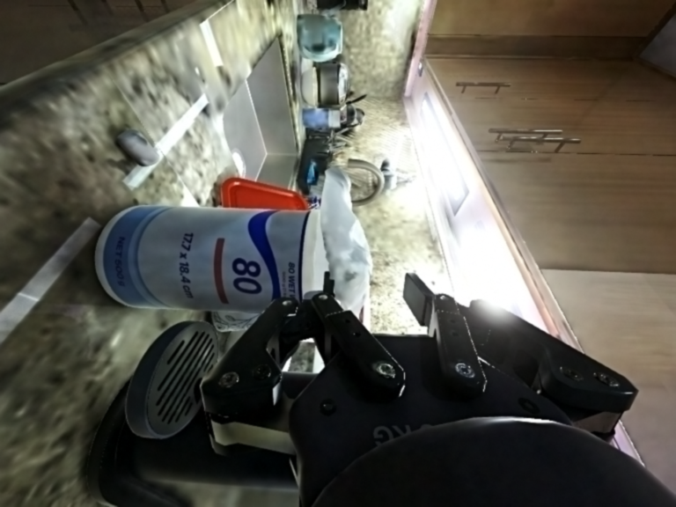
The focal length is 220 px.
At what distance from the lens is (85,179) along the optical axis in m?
0.18

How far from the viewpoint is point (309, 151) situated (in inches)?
39.71

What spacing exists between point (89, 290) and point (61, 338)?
38mm

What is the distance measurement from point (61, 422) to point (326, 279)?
0.769 feet

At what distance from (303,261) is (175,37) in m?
0.32

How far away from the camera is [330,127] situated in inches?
40.19

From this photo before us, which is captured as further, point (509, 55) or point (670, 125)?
point (509, 55)

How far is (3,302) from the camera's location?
139 millimetres

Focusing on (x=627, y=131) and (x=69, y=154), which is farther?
(x=627, y=131)

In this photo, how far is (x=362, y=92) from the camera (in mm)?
1547

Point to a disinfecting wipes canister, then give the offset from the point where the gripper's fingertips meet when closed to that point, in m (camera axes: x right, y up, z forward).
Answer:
[129, 253], offset (-0.196, 0.021, 0.014)

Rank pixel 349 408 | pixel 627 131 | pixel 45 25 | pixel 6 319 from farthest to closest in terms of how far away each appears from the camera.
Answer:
pixel 627 131 → pixel 45 25 → pixel 6 319 → pixel 349 408

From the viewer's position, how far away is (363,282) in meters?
0.16

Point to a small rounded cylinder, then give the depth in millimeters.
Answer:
(134, 143), 206 millimeters

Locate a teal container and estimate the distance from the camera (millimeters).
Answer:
(321,40), 844 millimeters

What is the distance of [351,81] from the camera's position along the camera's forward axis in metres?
1.50

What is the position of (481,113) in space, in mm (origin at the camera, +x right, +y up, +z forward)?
(514, 505, 802)

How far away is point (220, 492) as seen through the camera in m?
0.23

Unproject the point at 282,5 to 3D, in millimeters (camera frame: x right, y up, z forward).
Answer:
(-164, 736, 662)

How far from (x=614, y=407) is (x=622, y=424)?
1.315 feet

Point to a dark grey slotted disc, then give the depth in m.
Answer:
[160, 374], 0.165 m
